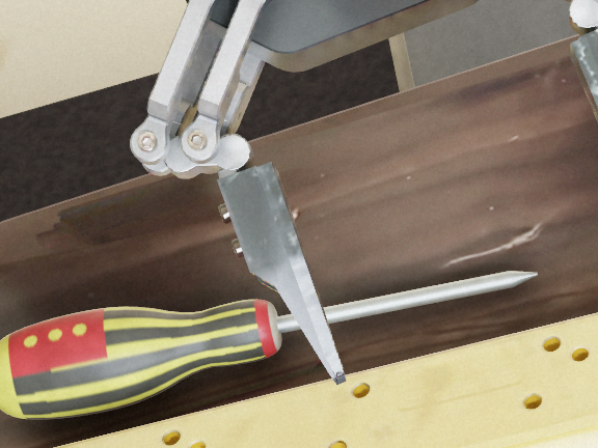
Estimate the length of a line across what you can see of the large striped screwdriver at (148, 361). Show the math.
Actual size ≈ 3.1 cm
Endpoints: (138, 307), (155, 395)
Apparent size = √((155 − 138)² + (395 − 307)²) = 90 px
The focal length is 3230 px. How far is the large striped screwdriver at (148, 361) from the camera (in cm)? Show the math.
Depth = focal length × actual size / apparent size = 3230 × 3.1 / 90 = 111.3 cm
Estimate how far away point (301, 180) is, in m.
1.182
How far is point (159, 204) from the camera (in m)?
1.193
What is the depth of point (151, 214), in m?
1.191
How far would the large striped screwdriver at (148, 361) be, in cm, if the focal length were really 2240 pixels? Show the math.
Depth = focal length × actual size / apparent size = 2240 × 3.1 / 90 = 77.2 cm
